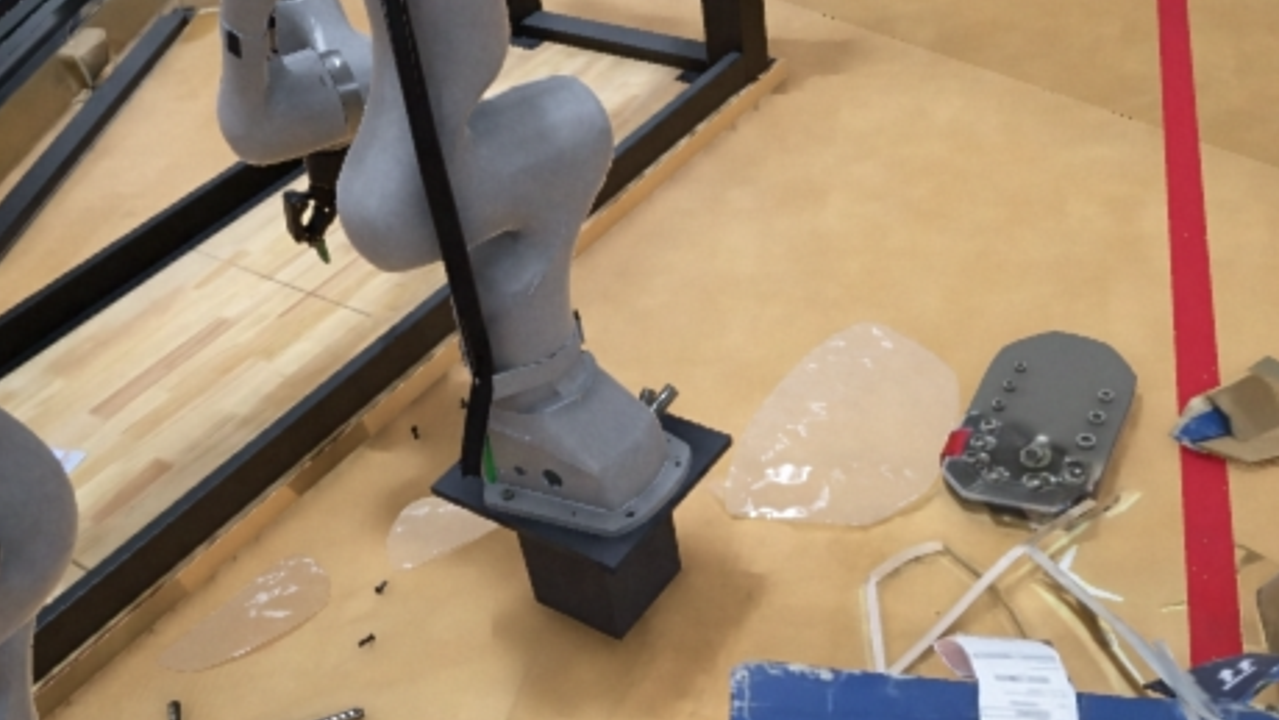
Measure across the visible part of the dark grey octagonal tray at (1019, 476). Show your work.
Real span ~ 17.9 cm
Edges: (970, 404), (1114, 458)
Span in the image = sqrt((1114 - 970)**2 + (458 - 404)**2) = 154 px
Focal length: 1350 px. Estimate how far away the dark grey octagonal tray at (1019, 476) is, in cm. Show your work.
Depth = focal length * real span / span in the image = 1350 * 17.9 / 154 = 156.9 cm
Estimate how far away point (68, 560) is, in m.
0.668
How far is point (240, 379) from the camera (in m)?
1.828
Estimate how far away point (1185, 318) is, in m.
1.743
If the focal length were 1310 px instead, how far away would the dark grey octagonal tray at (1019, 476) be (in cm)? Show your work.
Depth = focal length * real span / span in the image = 1310 * 17.9 / 154 = 152.3 cm
